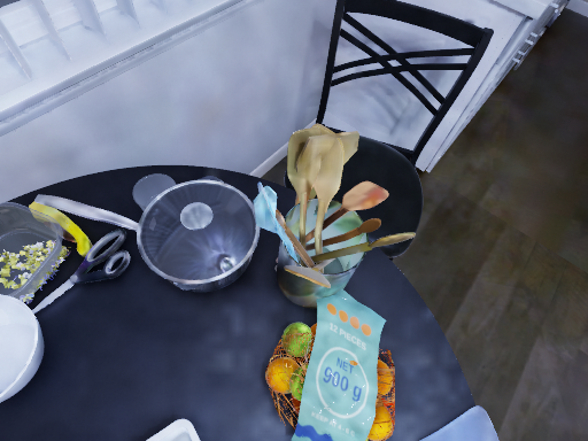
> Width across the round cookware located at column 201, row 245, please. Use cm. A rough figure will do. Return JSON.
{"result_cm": 20}
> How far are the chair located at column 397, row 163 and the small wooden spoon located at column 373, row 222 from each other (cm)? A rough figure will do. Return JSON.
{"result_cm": 75}
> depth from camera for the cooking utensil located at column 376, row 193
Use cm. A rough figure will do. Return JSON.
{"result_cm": 51}
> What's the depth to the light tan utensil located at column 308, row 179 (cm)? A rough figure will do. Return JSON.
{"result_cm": 52}
